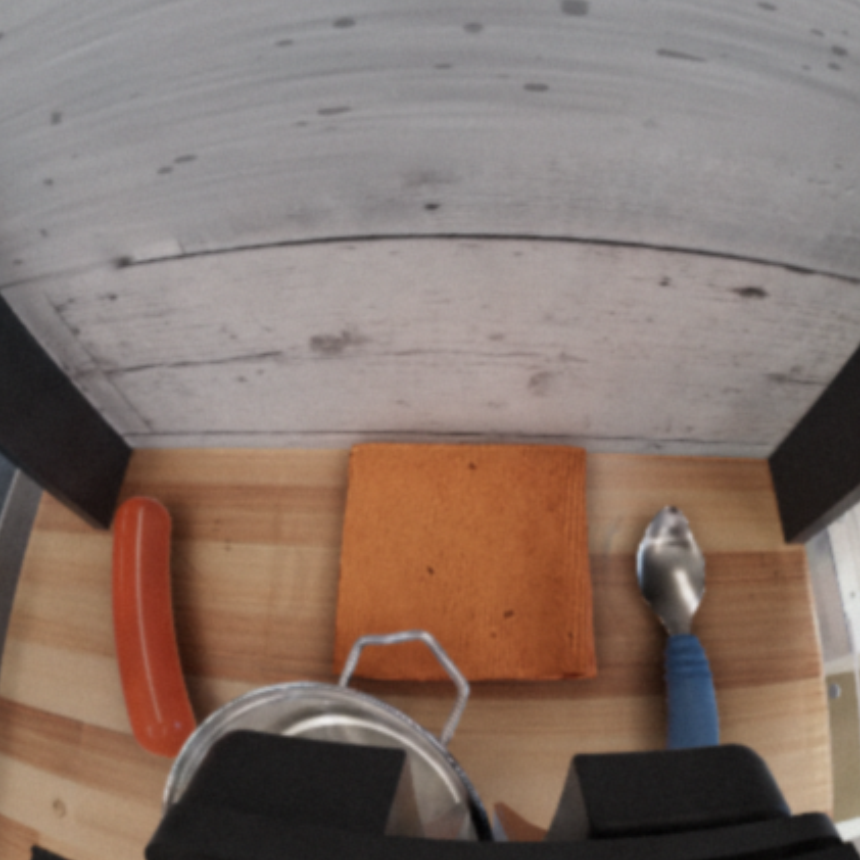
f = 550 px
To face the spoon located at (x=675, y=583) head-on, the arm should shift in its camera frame up.
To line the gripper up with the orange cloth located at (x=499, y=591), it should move 0.5 centimeters to the right and 3.1 centimeters up.
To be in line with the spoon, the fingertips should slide 7.8 centimeters to the right.
